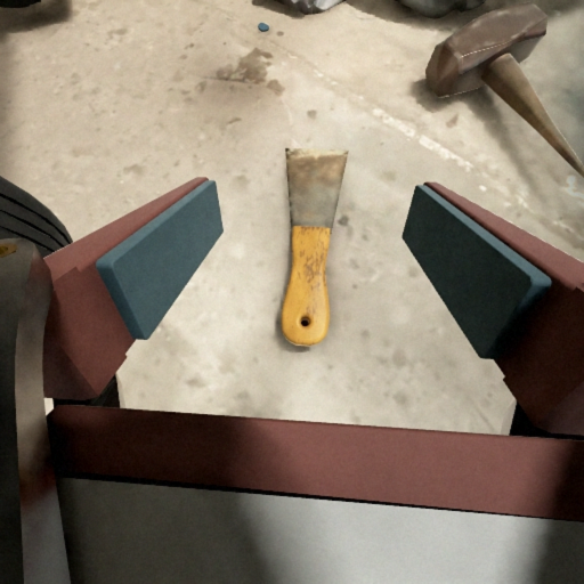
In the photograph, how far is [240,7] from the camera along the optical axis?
0.30 metres

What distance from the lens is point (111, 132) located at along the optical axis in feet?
0.87

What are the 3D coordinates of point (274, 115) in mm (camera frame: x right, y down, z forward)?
(-18, -178, 263)

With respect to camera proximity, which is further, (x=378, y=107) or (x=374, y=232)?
(x=378, y=107)

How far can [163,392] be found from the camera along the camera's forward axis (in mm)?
203

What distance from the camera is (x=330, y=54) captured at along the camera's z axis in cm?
28.0

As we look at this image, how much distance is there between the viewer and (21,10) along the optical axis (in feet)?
1.04

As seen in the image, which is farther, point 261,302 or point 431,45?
point 431,45

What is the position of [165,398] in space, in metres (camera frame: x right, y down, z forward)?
(-0.098, 0.083, 0.202)

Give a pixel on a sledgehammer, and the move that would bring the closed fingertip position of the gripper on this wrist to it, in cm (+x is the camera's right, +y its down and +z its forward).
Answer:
(500, 55), offset (17.6, -17.3, 12.6)

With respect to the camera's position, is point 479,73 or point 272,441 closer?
point 272,441

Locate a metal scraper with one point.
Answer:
(309, 203)

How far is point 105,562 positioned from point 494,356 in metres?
0.06

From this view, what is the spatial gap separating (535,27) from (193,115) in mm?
322

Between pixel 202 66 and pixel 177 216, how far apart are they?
0.32m

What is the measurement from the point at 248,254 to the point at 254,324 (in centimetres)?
6.2

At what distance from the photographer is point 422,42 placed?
10.95 inches

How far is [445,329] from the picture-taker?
206mm

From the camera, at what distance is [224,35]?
0.960ft
